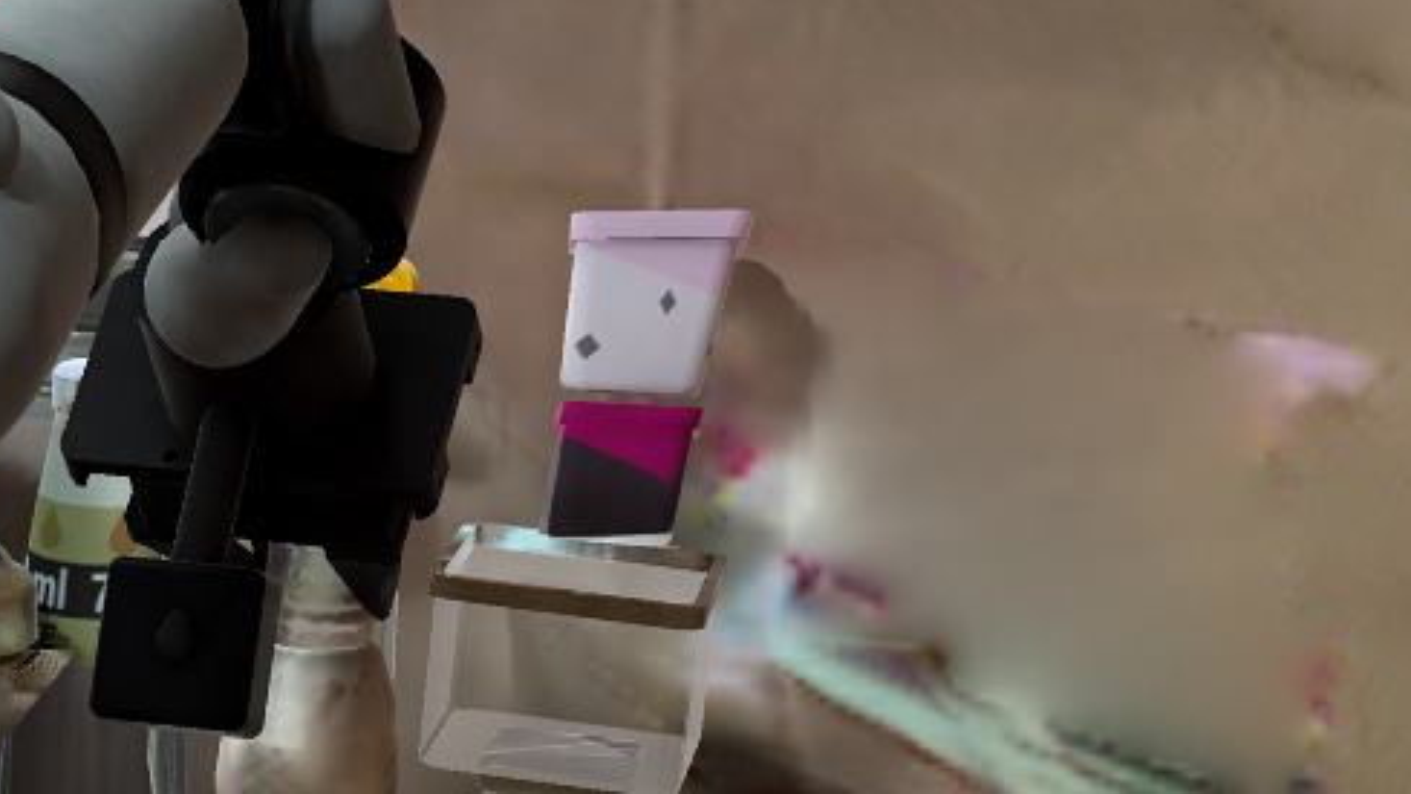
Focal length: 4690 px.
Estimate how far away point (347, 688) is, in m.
1.304
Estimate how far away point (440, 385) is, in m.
1.242
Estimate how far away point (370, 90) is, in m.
1.128
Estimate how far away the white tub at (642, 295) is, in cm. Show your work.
Real size: about 5.6 cm
Opposite edges: (651, 395), (663, 210)
Size in the image = sqrt((663 - 651)^2 + (395 - 210)^2) = 185 px
Depth = focal length * real size / size in the image = 4690 * 5.6 / 185 = 142.0 cm
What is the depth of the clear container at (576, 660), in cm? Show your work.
Real size: about 8.9 cm
Opposite edges: (430, 641), (706, 677)
Size in the image = sqrt((706 - 430)^2 + (677 - 641)^2) = 278 px
Depth = focal length * real size / size in the image = 4690 * 8.9 / 278 = 150.1 cm
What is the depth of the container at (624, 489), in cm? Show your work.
Real size: about 4.2 cm
Opposite edges: (615, 542), (626, 404)
Size in the image = sqrt((626 - 615)^2 + (542 - 404)^2) = 138 px
Depth = focal length * real size / size in the image = 4690 * 4.2 / 138 = 142.7 cm
